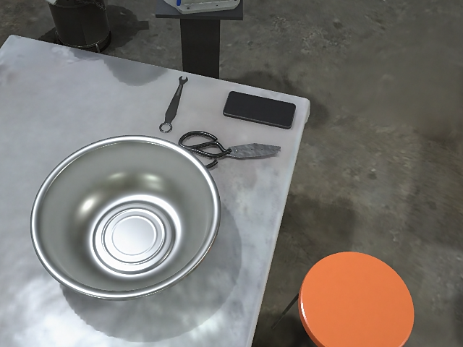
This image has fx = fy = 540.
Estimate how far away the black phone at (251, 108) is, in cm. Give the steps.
Physical span ≈ 16.5 cm
Edge pixels: (225, 103), (293, 117)
Span in pixels = √((293 - 225)² + (117 - 103)²) = 69 px
Distance = focal length × physical span / span in pixels = 540 × 16.5 / 69 = 129.1 cm
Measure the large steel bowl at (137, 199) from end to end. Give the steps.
Physical span ≈ 34.7 cm
Edge pixels: (30, 218), (220, 218)
Span in pixels = 220 - 30 = 190 px
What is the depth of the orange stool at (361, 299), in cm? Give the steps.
Physical span ≈ 26.3 cm
Edge pixels: (293, 299), (411, 299)
Span in pixels = 411 - 293 = 118 px
Distance = focal length × physical span / span in pixels = 540 × 26.3 / 118 = 120.4 cm
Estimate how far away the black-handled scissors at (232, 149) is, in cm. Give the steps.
Physical span ≈ 19.4 cm
Edge pixels: (179, 139), (263, 155)
Span in pixels = √((263 - 179)² + (155 - 139)²) = 86 px
Distance = focal length × physical span / span in pixels = 540 × 19.4 / 86 = 121.8 cm
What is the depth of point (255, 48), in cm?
207.7
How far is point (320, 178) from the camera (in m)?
1.75
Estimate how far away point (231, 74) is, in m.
2.00
